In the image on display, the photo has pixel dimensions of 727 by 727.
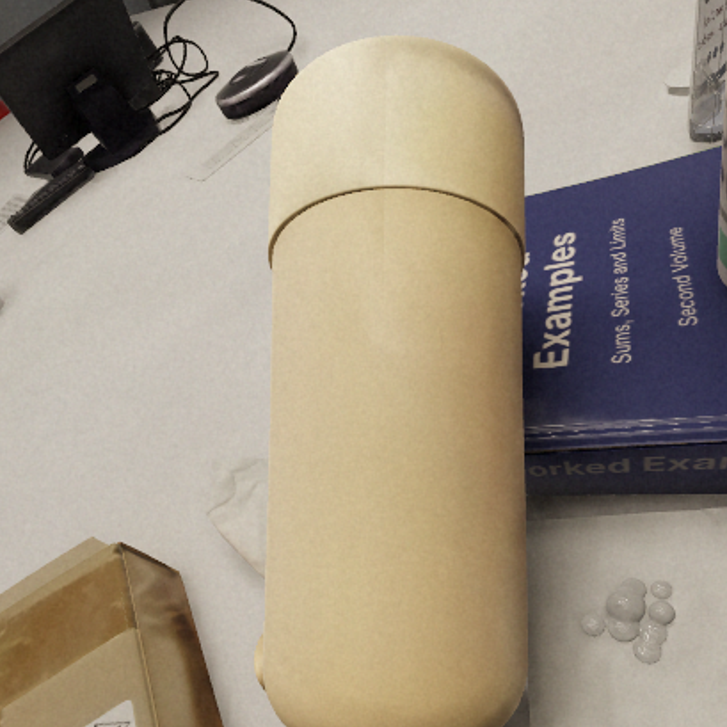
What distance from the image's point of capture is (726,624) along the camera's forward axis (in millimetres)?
146

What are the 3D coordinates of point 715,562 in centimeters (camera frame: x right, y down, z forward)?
(14.0, 7.8, 16.3)

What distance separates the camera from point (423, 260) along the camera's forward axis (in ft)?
0.488

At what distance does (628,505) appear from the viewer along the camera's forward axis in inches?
7.75

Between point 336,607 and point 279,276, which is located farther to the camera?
point 279,276

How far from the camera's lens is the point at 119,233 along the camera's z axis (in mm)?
800

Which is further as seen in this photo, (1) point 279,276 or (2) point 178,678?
(2) point 178,678

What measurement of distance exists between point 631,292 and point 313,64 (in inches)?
6.13

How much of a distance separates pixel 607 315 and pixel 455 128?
0.371ft

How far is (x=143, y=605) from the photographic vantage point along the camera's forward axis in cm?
23.5

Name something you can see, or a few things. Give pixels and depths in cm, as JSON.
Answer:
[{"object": "long black slab", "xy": [22, 223], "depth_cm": 104.4}, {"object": "black screen", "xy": [80, 38], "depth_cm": 102.2}, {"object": "tan water bottle", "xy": [409, 208], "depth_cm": 15.4}]

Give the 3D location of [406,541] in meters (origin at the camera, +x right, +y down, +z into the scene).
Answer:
(0.012, 0.048, 0.121)

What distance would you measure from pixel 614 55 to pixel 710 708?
539 mm

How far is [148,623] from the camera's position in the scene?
0.227m

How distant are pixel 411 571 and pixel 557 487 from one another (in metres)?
0.120

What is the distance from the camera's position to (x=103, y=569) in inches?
9.82

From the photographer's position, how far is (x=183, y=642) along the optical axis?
0.236m

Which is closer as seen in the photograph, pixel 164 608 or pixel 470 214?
pixel 470 214
